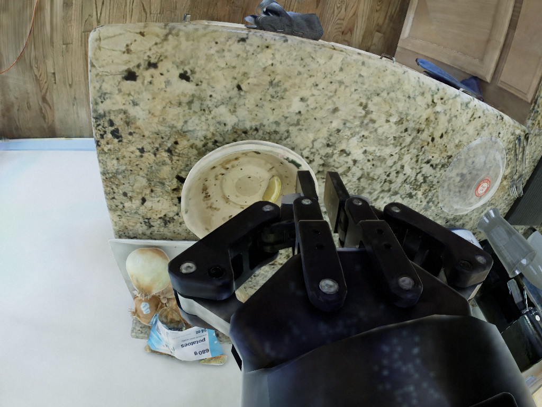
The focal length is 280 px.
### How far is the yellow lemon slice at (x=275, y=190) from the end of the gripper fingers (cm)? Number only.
26.8

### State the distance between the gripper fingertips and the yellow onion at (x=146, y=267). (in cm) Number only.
39.2

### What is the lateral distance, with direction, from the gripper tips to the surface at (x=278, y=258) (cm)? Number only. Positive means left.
1.0

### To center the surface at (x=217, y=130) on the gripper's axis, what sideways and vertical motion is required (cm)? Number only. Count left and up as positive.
(10.5, -2.7)

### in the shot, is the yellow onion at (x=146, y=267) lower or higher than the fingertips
Lower

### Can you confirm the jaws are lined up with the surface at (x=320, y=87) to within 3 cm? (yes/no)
No

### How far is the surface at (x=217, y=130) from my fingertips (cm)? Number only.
26.4

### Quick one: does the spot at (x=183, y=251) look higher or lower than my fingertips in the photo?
Lower

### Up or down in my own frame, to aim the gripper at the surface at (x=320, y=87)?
up

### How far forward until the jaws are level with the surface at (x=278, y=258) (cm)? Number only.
30.0

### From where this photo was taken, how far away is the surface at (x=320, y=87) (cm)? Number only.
37.0

